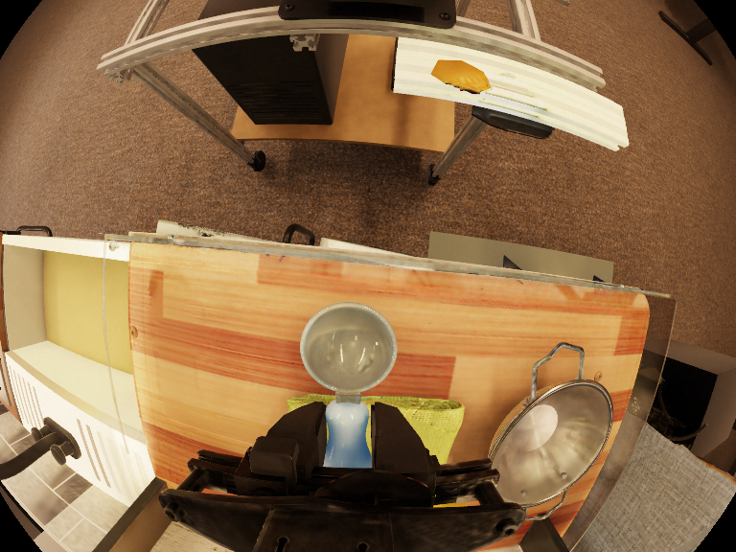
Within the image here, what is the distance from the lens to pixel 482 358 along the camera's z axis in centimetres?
15.7

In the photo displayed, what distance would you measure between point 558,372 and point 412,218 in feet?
1.81

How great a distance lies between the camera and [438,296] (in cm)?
15.5

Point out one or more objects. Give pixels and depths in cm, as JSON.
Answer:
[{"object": "scoop", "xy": [348, 337], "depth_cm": 11.9}, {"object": "silver metal vessel", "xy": [557, 459], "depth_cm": 15.1}]

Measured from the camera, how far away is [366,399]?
0.509 feet

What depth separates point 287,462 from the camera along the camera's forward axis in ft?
0.22

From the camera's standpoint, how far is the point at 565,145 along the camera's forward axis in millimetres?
659

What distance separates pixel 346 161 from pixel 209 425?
632 millimetres

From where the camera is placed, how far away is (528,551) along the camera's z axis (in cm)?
15.0

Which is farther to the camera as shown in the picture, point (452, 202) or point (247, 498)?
point (452, 202)

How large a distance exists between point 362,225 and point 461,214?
23.8cm

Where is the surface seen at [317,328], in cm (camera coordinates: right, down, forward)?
(-1.9, 2.0, 11.1)

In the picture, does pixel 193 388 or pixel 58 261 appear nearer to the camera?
pixel 193 388

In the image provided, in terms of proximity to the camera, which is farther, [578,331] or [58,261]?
[58,261]

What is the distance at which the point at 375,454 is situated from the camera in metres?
0.08

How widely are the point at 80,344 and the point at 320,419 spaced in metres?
0.41

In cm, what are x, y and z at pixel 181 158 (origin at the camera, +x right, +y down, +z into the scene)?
(-52.2, -32.9, 66.5)

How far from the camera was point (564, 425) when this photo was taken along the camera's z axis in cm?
15.7
